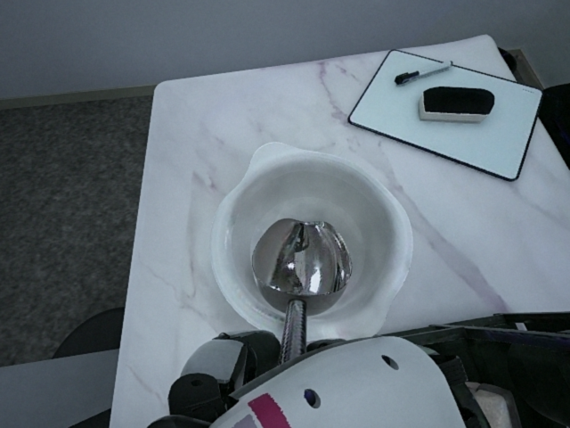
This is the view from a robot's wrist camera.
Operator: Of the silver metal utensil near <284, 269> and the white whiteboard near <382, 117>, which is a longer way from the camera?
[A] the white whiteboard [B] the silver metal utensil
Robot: A
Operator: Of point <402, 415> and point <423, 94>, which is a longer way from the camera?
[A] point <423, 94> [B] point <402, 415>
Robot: A
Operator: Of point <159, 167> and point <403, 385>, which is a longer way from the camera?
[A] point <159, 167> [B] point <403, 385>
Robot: A
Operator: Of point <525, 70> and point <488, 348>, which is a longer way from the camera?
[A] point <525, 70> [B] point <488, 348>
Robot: A
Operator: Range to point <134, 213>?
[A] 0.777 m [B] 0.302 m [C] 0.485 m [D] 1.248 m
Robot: D
